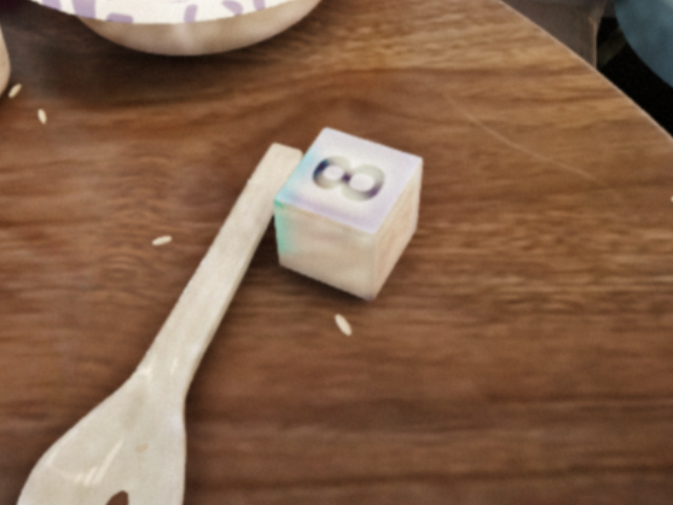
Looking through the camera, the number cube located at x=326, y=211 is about twenty-three centimetres away.
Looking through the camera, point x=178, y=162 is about twenty-eight centimetres away.
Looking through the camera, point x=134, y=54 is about thirty-two centimetres away.
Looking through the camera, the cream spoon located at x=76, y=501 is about twenty-one centimetres away.
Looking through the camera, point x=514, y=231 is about twenty-six centimetres away.
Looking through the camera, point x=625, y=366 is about twenty-four centimetres away.
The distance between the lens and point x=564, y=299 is twenty-five centimetres.
